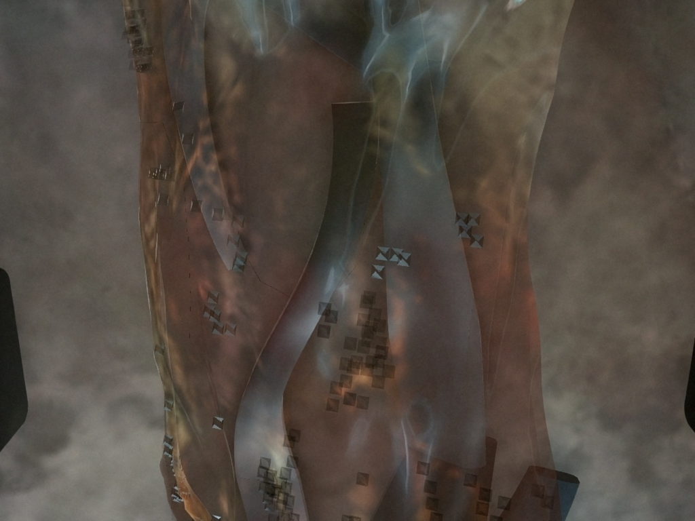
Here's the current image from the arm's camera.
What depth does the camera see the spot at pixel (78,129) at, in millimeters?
Maybe 120 mm.
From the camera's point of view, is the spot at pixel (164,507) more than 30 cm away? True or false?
false
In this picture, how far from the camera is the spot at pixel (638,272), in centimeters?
The depth is 12.8 cm.
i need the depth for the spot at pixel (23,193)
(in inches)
4.8 in or so.
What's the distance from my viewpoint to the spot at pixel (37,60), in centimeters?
Roughly 11.6 cm from the viewpoint.
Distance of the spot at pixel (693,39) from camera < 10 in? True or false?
true
